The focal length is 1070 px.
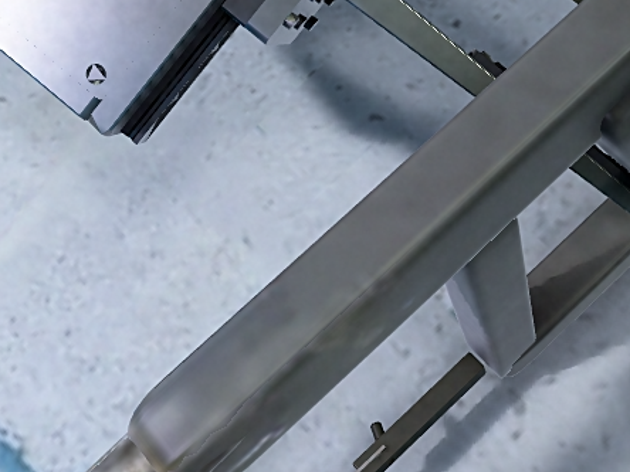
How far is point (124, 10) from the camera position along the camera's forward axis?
0.23 m

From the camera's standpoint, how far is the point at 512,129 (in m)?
0.18

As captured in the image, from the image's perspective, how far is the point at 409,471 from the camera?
0.30m

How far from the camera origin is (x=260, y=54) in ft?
1.16

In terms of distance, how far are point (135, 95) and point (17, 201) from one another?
5.35 inches

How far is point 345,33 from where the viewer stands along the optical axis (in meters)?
0.35

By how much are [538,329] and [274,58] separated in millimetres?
133

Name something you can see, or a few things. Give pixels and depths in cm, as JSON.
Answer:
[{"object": "grey hacksaw", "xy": [393, 240], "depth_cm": 17.5}]

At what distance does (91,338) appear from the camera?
13.17 inches

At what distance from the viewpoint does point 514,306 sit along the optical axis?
0.24m

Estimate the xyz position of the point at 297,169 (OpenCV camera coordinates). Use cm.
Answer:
(-0.5, -2.1, 33.6)

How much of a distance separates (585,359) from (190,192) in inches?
5.20

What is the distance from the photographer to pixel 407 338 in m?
0.31

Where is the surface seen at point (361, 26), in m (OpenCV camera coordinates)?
(0.015, -0.069, 0.347)
